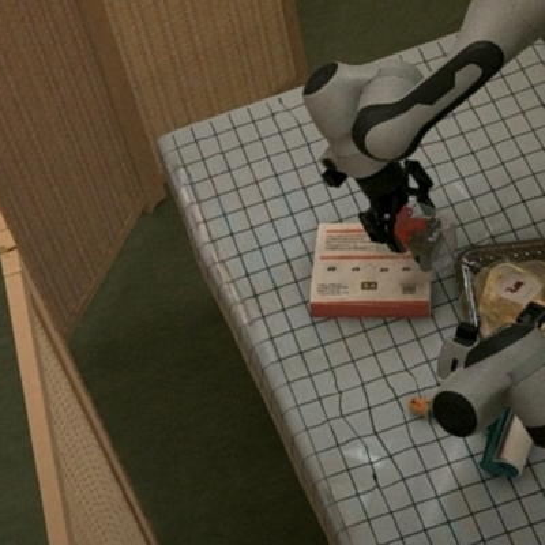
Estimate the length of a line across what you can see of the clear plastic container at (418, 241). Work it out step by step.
Real span ≈ 10.7 cm
Edge pixels: (405, 266), (435, 209)
Span in pixels = √((435 − 405)² + (266 − 209)²) = 64 px
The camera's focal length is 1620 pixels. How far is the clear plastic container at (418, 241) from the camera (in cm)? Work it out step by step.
Depth = focal length × real span / span in pixels = 1620 × 10.7 / 64 = 270.8 cm
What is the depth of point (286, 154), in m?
2.991
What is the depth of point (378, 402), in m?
2.656
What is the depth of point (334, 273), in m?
2.764
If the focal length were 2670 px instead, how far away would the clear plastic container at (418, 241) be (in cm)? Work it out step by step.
Depth = focal length × real span / span in pixels = 2670 × 10.7 / 64 = 446.4 cm
